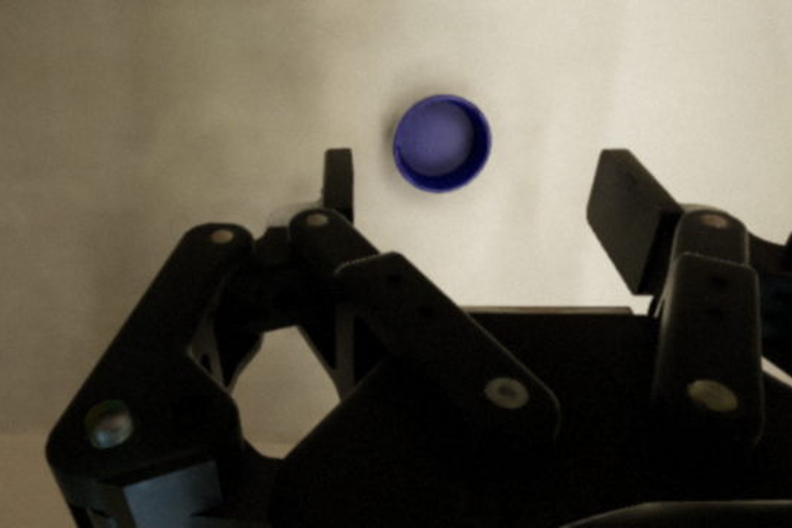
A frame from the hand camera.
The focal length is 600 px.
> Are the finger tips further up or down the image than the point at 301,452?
up
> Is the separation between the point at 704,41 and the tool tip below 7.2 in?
yes
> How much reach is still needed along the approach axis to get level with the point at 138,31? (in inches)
~1.6 in
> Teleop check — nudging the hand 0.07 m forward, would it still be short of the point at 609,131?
no
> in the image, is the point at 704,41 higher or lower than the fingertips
higher
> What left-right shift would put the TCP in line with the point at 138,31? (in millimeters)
left by 100 mm
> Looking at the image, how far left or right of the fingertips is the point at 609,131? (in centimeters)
right by 5.2 cm
